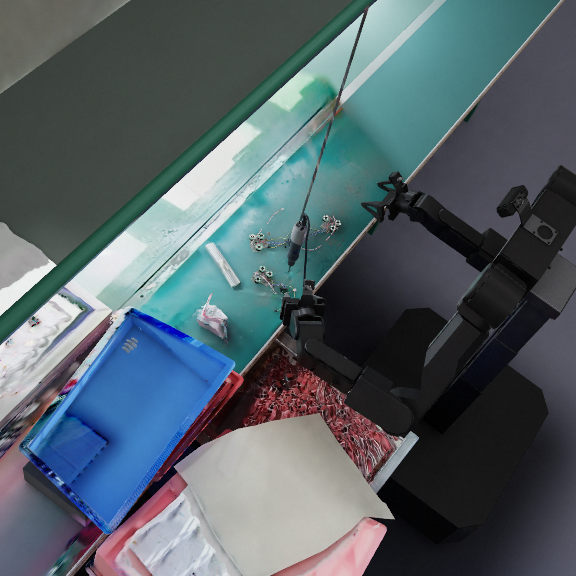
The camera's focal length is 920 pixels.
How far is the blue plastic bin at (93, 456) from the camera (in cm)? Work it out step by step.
Actual size: about 43.5 cm
Edge pixels: (63, 492), (181, 332)
Size in pixels = sqrt((181 - 63)^2 + (492 - 332)^2) = 199 px
Depth = focal length * actual size / size in pixels = 920 * 43.5 / 199 = 201.1 cm
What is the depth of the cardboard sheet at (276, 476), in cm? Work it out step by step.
Actual size: about 33.4 cm
Edge pixels: (254, 426), (312, 555)
Size in pixels = sqrt((312 - 254)^2 + (555 - 426)^2) = 141 px
Depth = focal length * actual size / size in pixels = 920 * 33.4 / 141 = 217.9 cm
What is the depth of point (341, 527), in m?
2.072
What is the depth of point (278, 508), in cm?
205.3
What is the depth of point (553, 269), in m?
2.306
